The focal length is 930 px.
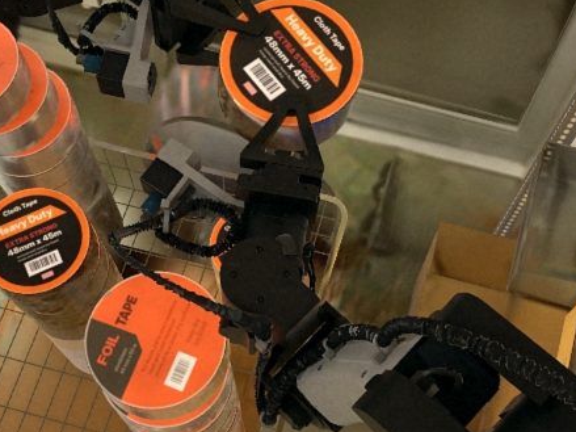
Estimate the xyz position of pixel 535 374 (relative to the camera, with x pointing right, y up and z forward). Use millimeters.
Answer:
(118, -76, 447)

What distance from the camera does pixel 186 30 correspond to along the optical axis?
2.850 ft

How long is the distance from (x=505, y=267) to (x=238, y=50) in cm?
100.0

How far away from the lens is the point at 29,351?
4.582 feet

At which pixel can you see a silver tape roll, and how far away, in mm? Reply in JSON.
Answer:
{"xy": [46, 99], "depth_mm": 1058}

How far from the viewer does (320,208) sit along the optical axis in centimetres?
143.1

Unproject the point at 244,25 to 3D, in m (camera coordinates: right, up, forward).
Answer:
(-0.037, 0.163, 0.800)

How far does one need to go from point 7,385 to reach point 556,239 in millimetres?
873

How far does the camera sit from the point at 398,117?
7.206 ft

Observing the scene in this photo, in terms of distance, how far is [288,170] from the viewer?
2.422 ft

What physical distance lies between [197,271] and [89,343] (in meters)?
0.62

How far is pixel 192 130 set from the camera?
1296mm

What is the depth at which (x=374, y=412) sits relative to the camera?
492 mm

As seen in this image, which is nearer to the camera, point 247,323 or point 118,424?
point 247,323

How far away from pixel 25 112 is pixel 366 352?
610mm

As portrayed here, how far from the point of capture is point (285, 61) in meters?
0.80

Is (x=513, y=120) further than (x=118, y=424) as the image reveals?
Yes

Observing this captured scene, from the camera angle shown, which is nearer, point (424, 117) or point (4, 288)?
point (4, 288)
